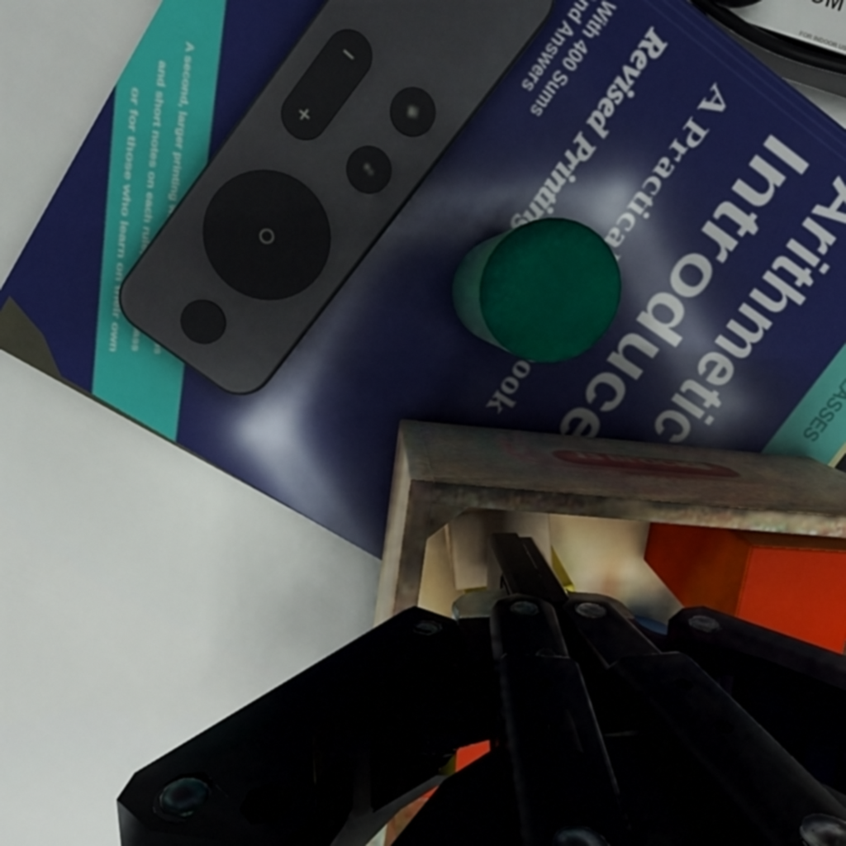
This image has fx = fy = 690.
Input: Checking alignment with the dark grey remote @ 309,142: does the arm go left or right?
A) left
B) right
Output: A)
Input: To get the tool pointing straight at the coiled black cable @ 797,56, which way do I go and by how much?
A) left: 0.10 meters, up: 0.14 meters
B) left: 0.10 meters, down: 0.14 meters
C) right: 0.10 meters, up: 0.14 meters
D) right: 0.10 meters, down: 0.14 meters
Output: C)
Input: Is point 728,233 right of the gripper or left of it?
A) left
B) right
Output: B)
Input: Tell me which way, left or right, the TCP should go for point 372,205.
A) left
B) right
Output: A)
Input: Along the gripper's pointing direction, would the dark grey remote @ 309,142 lie beyond a 0.09 meters advance?
A) Yes
B) No
Output: B)
